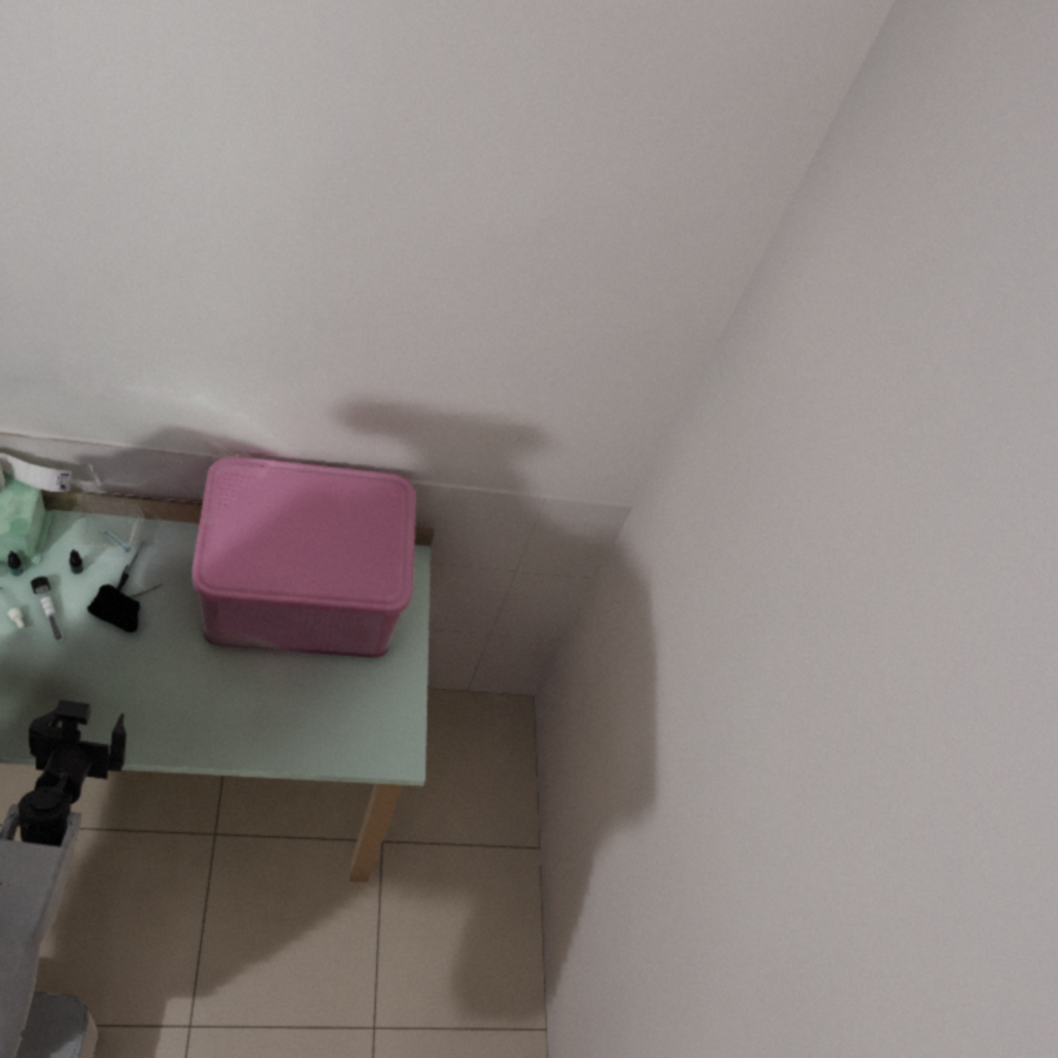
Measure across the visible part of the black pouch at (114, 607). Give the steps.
Physical size: about 9.3 cm
Edge pixels: (96, 596), (137, 621)
Apparent size = sqrt((137 - 96)^2 + (621 - 596)^2) = 48 px
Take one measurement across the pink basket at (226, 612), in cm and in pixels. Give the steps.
Physical size: about 35.4 cm
Edge pixels: (201, 613), (395, 630)
Apparent size = sqrt((395 - 201)^2 + (630 - 613)^2) = 195 px
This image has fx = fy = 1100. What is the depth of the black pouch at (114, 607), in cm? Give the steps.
Depth = focal length * physical size / apparent size = 1100 * 9.3 / 48 = 213.1 cm
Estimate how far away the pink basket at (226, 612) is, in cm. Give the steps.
Depth = focal length * physical size / apparent size = 1100 * 35.4 / 195 = 199.7 cm
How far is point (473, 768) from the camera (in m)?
2.88
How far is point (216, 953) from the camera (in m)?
2.49
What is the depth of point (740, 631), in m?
1.69
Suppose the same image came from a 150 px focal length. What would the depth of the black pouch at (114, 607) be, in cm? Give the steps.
Depth = focal length * physical size / apparent size = 150 * 9.3 / 48 = 29.1 cm
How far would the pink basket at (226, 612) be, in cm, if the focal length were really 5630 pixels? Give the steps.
Depth = focal length * physical size / apparent size = 5630 * 35.4 / 195 = 1022.1 cm
